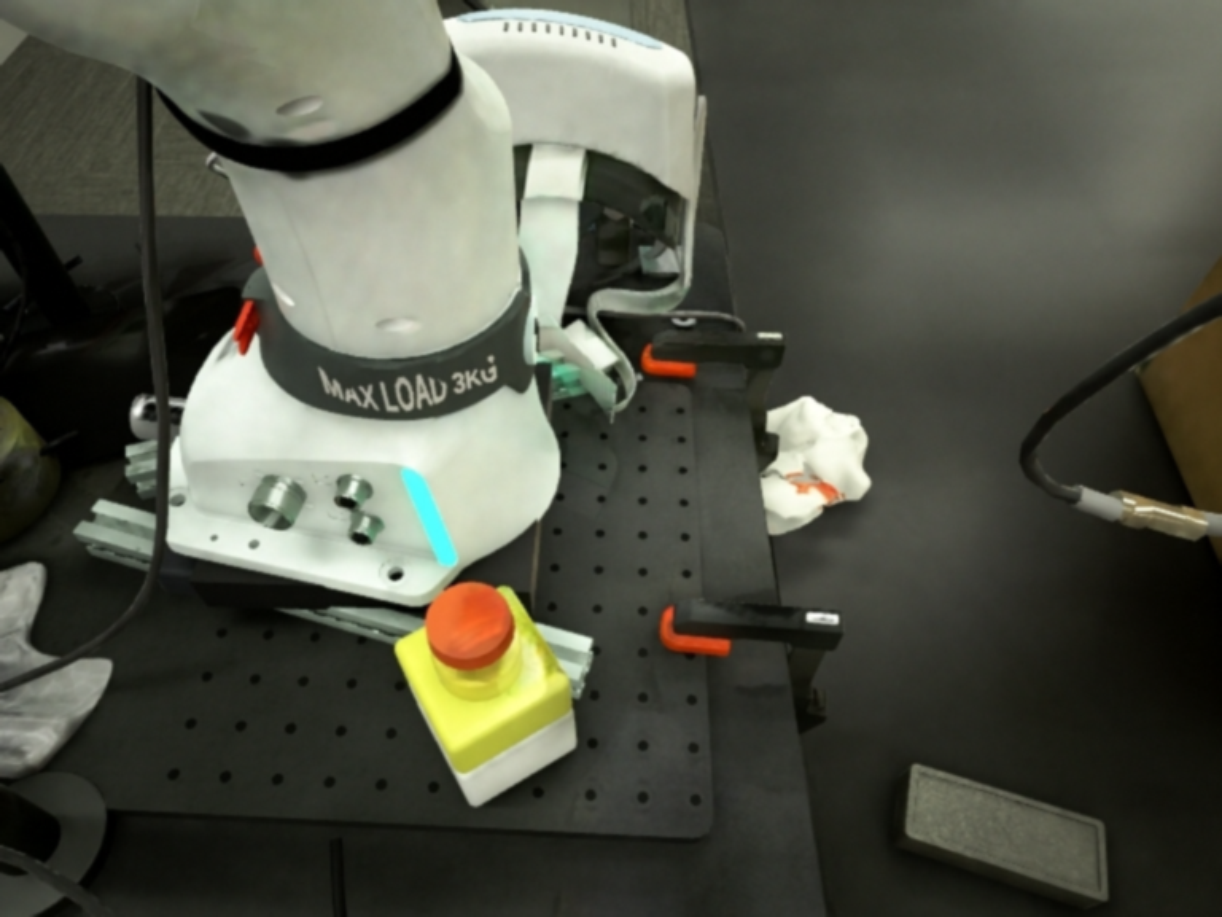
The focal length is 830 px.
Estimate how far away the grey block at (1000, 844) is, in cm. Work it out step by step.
Actual size: about 5.7 cm
Edges: (989, 878), (1018, 794)
Size in pixels = sqrt((1018 - 989)^2 + (878 - 794)^2) = 89 px
Depth = focal length * actual size / size in pixels = 830 * 5.7 / 89 = 53.2 cm
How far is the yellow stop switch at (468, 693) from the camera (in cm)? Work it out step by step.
Actual size: about 6.3 cm
Edges: (424, 718), (550, 649)
Size in pixels = sqrt((550 - 424)^2 + (718 - 649)^2) = 144 px
Depth = focal length * actual size / size in pixels = 830 * 6.3 / 144 = 36.3 cm
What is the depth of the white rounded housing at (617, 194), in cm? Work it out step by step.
Actual size: about 11.7 cm
Edges: (520, 223), (700, 171)
Size in pixels = sqrt((700 - 520)^2 + (223 - 171)^2) = 187 px
Depth = focal length * actual size / size in pixels = 830 * 11.7 / 187 = 51.9 cm
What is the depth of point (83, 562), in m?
0.498
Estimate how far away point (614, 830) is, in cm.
41.1
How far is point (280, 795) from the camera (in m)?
0.418
